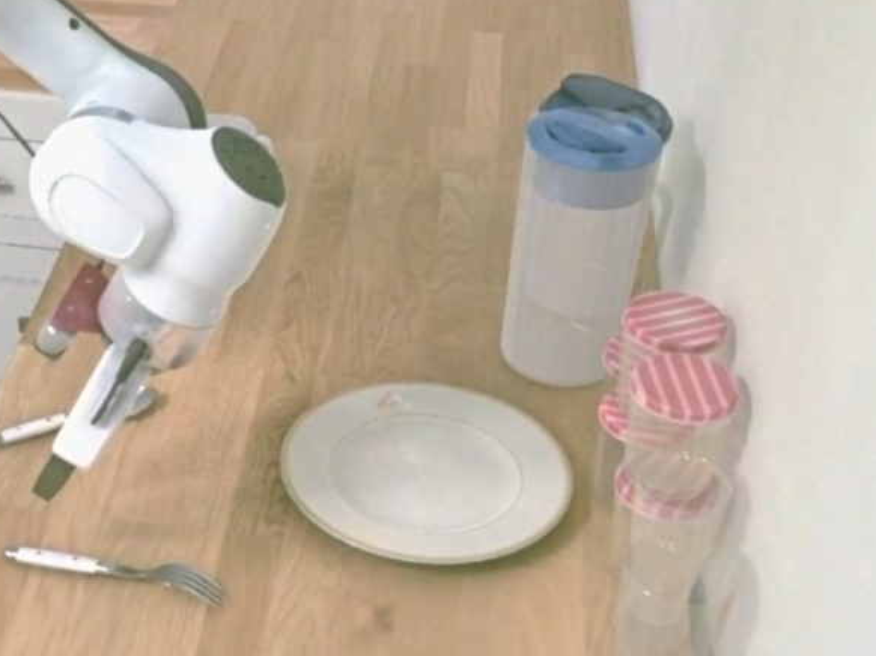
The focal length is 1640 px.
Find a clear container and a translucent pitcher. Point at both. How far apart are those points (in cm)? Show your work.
Clear container: at (697, 581), depth ≈ 122.4 cm
Translucent pitcher: at (574, 297), depth ≈ 152.7 cm
Offset across the image ≈ 23.3 cm
Depth offset = 152.7 − 122.4 = 30.3 cm
Total distance = √(offset across the image² + depth offset²) = √(23.3² + 30.3²) = 38.2 cm
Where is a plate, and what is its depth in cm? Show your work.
Location: (435, 494)
Edges: (280, 457), (573, 487)
Span in the image = √((573 − 280)² + (487 − 457)²) = 295 px
Physical span ≈ 25.8 cm
Depth = focal length × physical span ÷ span in the image = 1640 × 25.8 ÷ 295 = 143.4 cm
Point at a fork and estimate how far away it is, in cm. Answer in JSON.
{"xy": [59, 561], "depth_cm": 135.9}
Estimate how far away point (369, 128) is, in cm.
203.8
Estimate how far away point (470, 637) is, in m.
1.313
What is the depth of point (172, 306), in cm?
121.2
